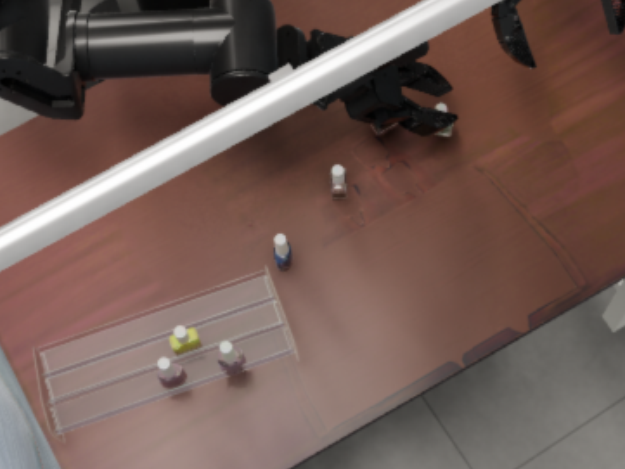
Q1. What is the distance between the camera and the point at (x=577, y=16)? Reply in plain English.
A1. The scene depth at the point at (x=577, y=16) is 1.86 meters.

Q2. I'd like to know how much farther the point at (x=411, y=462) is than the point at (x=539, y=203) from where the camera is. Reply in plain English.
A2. The camera's distance to the point at (x=411, y=462) is greater than its distance to the point at (x=539, y=203) by 0.63 meters.

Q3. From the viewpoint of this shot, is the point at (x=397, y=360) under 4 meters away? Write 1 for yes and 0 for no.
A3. 1

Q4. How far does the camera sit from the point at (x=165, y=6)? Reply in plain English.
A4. From the viewpoint of this photo, the point at (x=165, y=6) is 1.98 meters away.

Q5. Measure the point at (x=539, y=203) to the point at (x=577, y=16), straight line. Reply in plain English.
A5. The distance from the point at (x=539, y=203) to the point at (x=577, y=16) is 0.28 meters.

